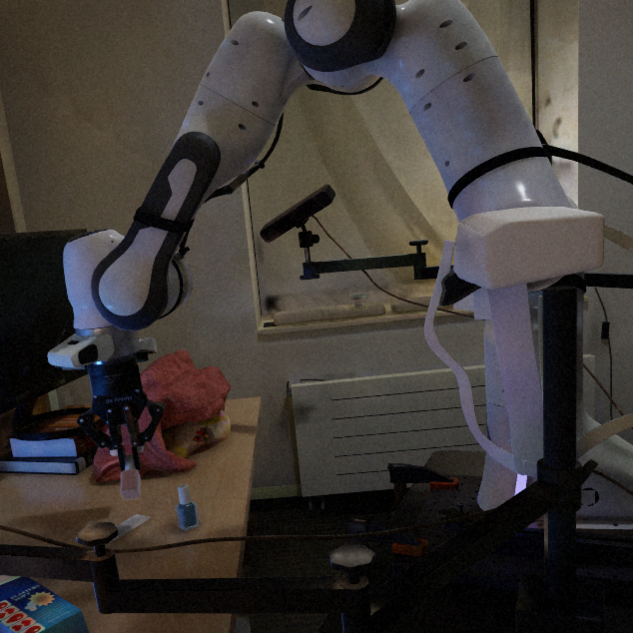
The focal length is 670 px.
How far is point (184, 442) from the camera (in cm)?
134.4
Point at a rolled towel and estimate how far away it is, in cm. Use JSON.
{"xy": [366, 312], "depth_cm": 266.3}
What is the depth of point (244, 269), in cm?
263.6
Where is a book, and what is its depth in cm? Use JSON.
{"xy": [62, 464], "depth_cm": 135.1}
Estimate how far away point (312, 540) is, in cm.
255.3
